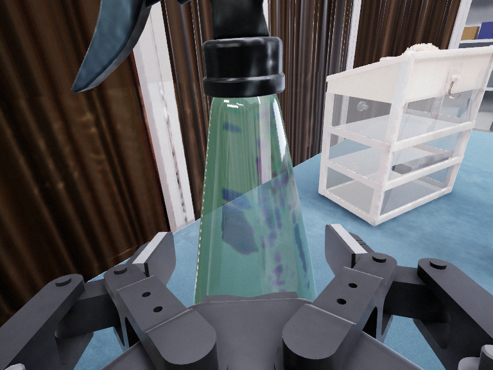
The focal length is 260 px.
Compute the left/right, up/down and forward/back components of the move to pixel (398, 94), in the hand frame. Measure in centimetres. Answer in JSON. Positive means right and up and forward.
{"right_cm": 19.2, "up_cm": 10.6, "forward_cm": 20.9}
tcp to pixel (322, 177) along the approach axis, how far
Measure in centimetres. Answer in JSON.
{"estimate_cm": 35.3}
State whether pixel (370, 182) appears left or right of the gripper. Answer in JSON.
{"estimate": "right"}
how far left or right do the fingers have to go to be in line with pixel (322, 177)
Measure in centimetres. Answer in JSON. Positive means right.
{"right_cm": 14.4}
